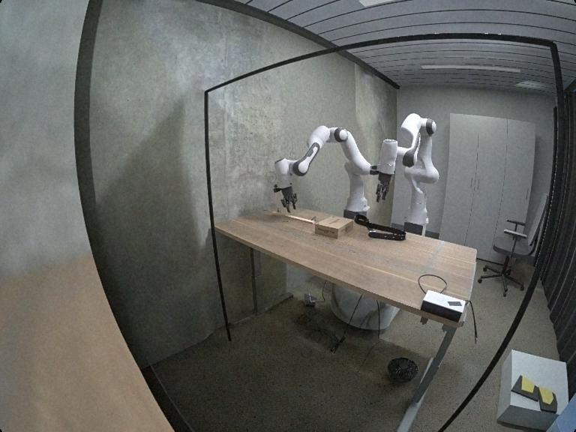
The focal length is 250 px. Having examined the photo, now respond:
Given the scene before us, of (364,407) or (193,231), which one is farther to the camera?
(193,231)

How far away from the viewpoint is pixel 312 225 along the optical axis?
1.540 metres

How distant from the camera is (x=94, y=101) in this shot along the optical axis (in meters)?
0.851

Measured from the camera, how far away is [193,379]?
1.255 meters

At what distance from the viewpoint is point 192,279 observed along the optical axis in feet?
4.891

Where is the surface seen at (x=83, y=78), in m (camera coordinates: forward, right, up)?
(0.770, -0.990, 0.667)

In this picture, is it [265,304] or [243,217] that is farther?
[265,304]

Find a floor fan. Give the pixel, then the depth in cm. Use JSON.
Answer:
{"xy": [403, 374], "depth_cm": 116.1}

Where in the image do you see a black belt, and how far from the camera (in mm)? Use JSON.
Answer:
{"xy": [402, 233], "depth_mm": 1313}

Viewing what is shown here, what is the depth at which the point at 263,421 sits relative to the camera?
39.62 inches

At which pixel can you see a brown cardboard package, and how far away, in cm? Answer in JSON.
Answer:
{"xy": [340, 226], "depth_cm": 131.8}

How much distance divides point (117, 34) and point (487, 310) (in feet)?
11.289

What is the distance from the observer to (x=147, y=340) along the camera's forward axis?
1279 mm

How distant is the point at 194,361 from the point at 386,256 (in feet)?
4.608

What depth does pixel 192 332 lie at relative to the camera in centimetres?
154.1

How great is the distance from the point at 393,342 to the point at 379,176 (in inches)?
48.37

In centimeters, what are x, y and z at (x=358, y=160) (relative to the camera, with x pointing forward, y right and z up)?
(172.0, 51.1, 40.7)

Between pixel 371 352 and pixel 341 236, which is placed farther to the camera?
pixel 371 352

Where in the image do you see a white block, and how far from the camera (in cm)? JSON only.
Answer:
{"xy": [517, 369], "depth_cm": 84.5}

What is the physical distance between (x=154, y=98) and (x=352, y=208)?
154.8cm

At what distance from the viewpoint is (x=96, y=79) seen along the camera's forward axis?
2.695 feet
